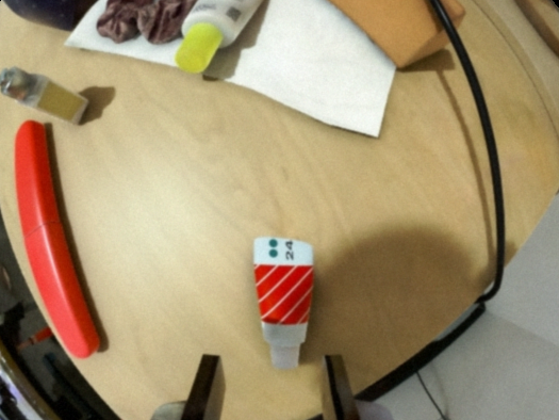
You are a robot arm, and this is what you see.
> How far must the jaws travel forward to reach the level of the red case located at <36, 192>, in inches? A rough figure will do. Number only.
2
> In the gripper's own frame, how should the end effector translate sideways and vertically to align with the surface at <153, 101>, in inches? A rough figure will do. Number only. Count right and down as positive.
[-3, -5]
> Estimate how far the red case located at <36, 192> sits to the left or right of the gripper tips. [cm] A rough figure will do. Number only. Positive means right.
-18
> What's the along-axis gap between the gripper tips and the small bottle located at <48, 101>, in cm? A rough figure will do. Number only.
4
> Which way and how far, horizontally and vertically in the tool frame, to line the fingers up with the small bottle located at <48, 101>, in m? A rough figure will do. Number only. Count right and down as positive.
[-0.15, -0.14]
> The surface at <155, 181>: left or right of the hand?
left
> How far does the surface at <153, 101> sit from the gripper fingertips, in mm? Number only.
175
